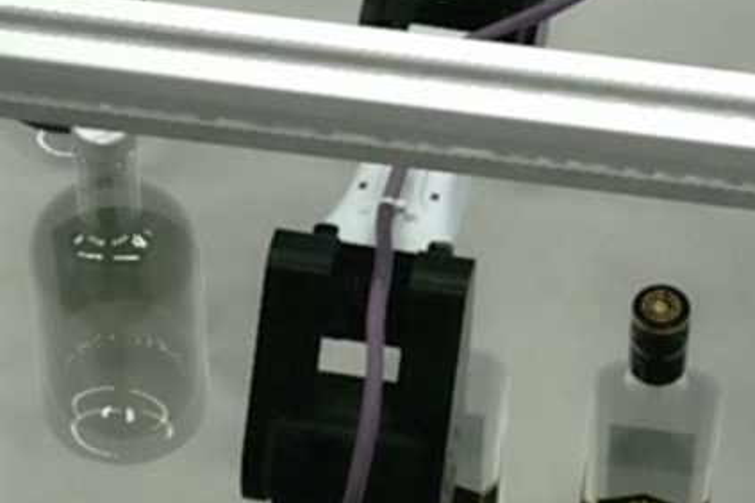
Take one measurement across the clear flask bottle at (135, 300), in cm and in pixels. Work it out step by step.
Real size ~ 9.1 cm
Opposite edges: (30, 310), (203, 295)
Size in pixels = sqrt((203 - 30)**2 + (310 - 295)**2) = 174 px
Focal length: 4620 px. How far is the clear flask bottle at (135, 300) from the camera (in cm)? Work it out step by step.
Depth = focal length * real size / size in pixels = 4620 * 9.1 / 174 = 241.6 cm
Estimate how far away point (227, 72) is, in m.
1.374
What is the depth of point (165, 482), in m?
2.514
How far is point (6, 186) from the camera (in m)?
2.633
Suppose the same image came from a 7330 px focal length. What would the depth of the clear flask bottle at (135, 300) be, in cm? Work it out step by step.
Depth = focal length * real size / size in pixels = 7330 * 9.1 / 174 = 383.4 cm
